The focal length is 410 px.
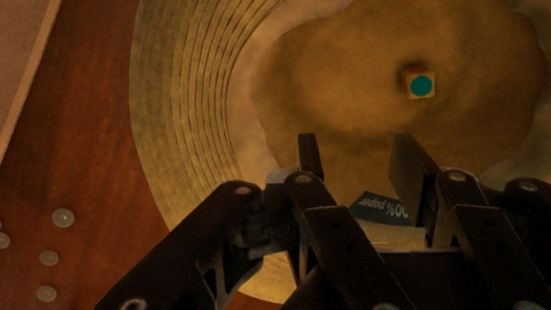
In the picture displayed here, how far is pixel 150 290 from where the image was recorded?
8.2 cm

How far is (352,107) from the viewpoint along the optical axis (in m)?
0.338

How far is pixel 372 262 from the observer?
8.3 centimetres

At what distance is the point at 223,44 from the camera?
212 millimetres

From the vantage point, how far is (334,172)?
325mm

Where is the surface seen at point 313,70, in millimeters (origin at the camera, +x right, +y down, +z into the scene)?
(30, -68, 324)

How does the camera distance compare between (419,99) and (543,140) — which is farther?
(419,99)

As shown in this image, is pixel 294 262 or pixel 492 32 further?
pixel 492 32

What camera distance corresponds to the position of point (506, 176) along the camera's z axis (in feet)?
0.838

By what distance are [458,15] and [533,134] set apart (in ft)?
0.343

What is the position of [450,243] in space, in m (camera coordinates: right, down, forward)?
(0.044, 0.022, 0.103)

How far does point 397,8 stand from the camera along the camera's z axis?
0.997 ft

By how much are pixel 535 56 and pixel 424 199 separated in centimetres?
20.2

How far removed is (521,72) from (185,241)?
0.920 feet

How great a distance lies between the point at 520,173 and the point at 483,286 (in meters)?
0.207

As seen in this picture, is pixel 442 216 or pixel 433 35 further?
pixel 433 35

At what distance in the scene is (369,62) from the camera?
322mm
